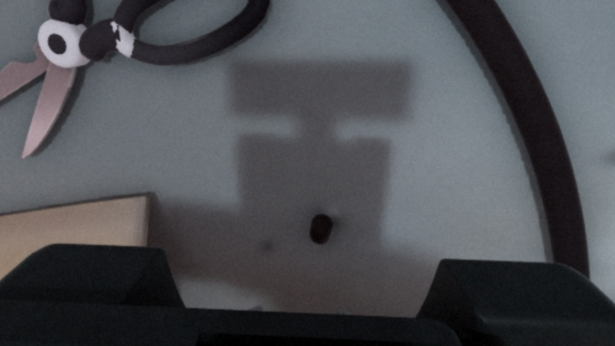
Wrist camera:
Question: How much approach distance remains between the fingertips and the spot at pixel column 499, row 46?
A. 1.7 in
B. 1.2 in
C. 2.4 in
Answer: A. 1.7 in

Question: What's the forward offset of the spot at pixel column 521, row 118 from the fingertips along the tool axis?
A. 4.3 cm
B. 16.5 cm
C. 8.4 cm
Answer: A. 4.3 cm

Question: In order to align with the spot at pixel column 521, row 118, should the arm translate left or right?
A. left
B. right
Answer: B. right

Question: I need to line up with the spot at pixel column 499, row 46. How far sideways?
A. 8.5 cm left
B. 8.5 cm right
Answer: B. 8.5 cm right

